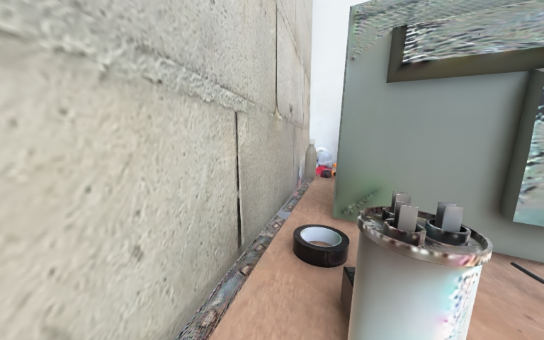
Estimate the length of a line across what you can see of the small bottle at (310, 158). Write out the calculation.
Actual span ≈ 12.2 cm
Opposite edges: (309, 178), (312, 138)
Span in the image = √((312 − 309)² + (178 − 138)²) = 40 px
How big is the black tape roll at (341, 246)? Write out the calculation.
Actual span ≈ 5.8 cm
Opposite edges: (292, 246), (349, 246)
Span in the image = 349 − 292 = 57 px
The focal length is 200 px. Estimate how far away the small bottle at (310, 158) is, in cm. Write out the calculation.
Distance from the camera = focal length × actual span ÷ span in the image = 200 × 12.2 ÷ 40 = 61.0 cm
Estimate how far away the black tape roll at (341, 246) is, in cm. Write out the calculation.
Distance from the camera = focal length × actual span ÷ span in the image = 200 × 5.8 ÷ 57 = 20.4 cm
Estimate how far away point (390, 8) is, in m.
0.252
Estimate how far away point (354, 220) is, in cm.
30.5
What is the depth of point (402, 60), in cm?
23.2
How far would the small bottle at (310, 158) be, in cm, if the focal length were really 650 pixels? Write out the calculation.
Distance from the camera = focal length × actual span ÷ span in the image = 650 × 12.2 ÷ 40 = 198.2 cm
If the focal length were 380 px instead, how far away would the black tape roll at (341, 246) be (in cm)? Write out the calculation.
Distance from the camera = focal length × actual span ÷ span in the image = 380 × 5.8 ÷ 57 = 38.7 cm
